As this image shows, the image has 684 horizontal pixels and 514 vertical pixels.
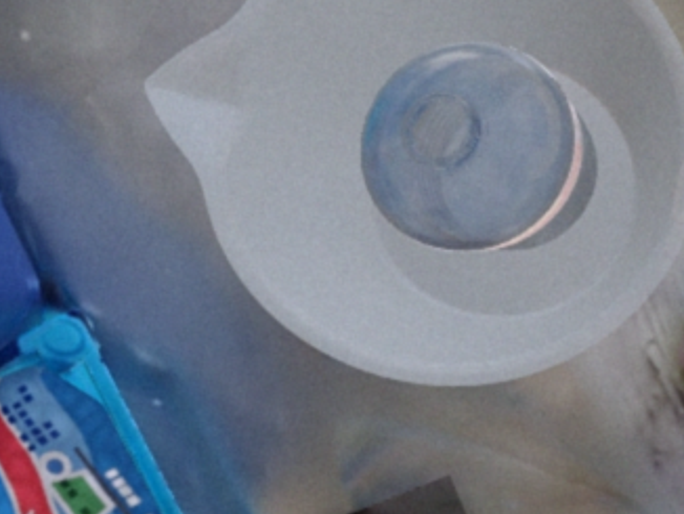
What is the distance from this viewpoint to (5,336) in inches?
33.63

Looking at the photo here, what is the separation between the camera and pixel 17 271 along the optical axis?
2.843 feet

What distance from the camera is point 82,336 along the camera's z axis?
850 millimetres

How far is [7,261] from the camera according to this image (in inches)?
33.75

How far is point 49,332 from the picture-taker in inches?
33.62

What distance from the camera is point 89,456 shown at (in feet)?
2.731

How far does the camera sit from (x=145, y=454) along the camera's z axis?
2.765ft
